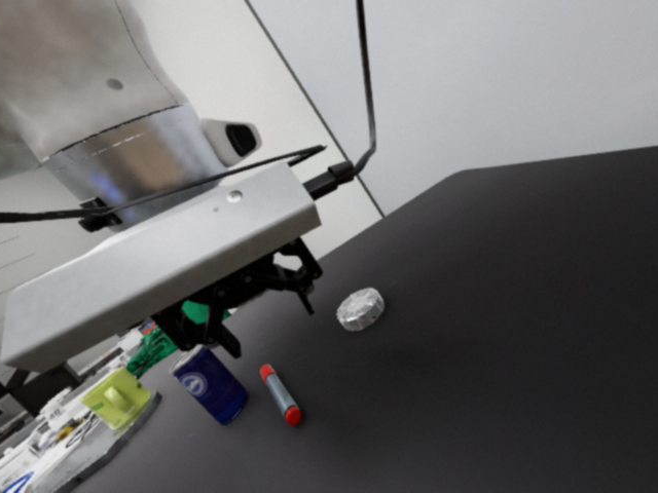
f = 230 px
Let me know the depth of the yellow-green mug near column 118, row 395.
44.7 centimeters
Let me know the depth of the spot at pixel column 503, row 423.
15.2 centimeters
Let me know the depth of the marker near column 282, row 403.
25.3 centimeters
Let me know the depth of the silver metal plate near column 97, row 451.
43.1 centimeters
